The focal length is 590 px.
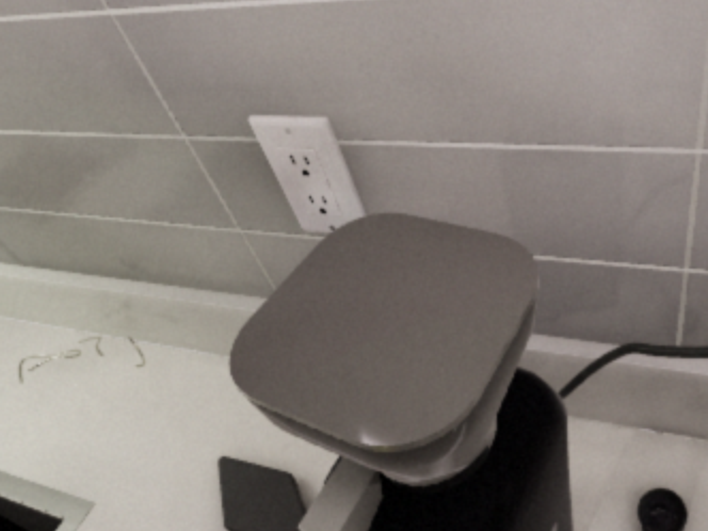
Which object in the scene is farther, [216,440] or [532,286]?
[216,440]

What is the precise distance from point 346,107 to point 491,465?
263 mm

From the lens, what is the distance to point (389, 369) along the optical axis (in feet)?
0.75

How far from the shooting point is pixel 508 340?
0.743 ft

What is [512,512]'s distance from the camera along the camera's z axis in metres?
0.30

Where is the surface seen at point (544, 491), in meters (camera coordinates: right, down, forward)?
(0.115, 0.135, 0.332)

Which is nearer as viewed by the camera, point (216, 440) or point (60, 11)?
point (60, 11)

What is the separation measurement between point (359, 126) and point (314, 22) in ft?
0.25

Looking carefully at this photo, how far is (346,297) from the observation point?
0.877ft

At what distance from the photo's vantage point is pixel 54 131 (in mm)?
610

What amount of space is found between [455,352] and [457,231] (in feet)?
0.26

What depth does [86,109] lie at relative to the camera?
0.56 m

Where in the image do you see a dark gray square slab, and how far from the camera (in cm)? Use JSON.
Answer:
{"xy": [271, 500], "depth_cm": 58.8}

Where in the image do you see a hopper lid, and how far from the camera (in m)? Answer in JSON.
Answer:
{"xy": [404, 346], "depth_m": 0.233}

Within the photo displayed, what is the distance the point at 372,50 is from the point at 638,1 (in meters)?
0.17

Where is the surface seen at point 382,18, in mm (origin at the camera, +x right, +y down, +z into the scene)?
(22, -151, 363)

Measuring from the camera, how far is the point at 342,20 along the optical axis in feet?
1.24

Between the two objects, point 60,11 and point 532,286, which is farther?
point 60,11

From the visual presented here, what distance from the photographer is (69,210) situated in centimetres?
70.8
